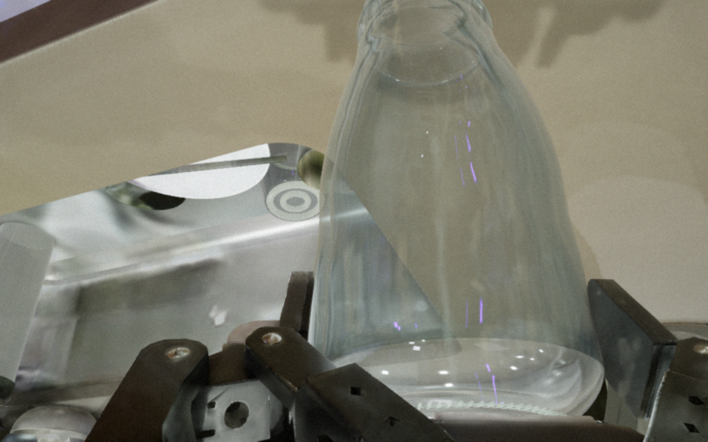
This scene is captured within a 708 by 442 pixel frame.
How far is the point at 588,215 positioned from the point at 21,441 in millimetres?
856

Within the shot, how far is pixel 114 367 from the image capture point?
2.594 feet

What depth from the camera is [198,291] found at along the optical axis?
79.9 centimetres

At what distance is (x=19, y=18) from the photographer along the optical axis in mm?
269

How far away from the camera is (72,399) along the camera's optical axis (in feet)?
2.576

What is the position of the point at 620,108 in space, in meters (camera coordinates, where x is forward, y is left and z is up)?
(0.270, -0.134, 0.057)

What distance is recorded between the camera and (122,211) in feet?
2.494

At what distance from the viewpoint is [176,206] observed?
2.454 ft

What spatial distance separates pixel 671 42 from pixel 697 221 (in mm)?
171

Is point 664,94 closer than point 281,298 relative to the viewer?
Yes

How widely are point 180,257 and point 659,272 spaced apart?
0.660 meters

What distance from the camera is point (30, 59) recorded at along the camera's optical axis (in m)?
0.248

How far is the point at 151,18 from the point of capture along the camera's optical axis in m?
0.229

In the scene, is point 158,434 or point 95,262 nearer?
point 158,434

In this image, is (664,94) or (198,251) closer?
(664,94)

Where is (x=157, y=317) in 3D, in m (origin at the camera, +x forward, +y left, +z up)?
(0.805, 0.293, -0.144)

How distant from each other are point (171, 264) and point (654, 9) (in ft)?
2.494
